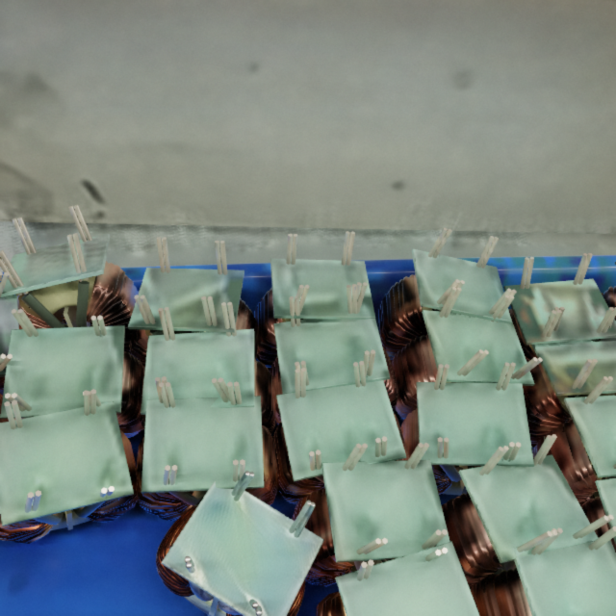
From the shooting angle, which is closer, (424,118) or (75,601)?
(75,601)

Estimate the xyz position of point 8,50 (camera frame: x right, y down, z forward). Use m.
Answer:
(-0.099, -0.085, 0.242)

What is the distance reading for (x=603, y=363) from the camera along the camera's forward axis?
0.810 ft

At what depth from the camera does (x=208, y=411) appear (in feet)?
0.705

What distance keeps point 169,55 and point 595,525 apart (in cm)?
20.0

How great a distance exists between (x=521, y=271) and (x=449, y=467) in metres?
0.104

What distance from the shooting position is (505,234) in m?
0.345

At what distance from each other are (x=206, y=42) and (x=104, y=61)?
0.117 ft

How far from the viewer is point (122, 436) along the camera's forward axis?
0.727ft

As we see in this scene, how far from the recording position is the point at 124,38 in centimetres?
24.3

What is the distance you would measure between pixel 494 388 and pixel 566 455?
33mm

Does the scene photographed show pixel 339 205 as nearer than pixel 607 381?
No

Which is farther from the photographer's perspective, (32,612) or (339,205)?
(339,205)

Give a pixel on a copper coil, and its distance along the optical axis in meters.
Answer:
(256, 564), 0.193 meters

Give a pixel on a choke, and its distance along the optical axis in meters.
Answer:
(89, 449), 0.203 meters

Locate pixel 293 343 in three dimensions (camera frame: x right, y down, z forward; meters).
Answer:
(-0.005, 0.011, 0.238)

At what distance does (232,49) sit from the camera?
0.250 meters

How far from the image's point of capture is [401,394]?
251 millimetres

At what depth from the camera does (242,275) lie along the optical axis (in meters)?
0.246
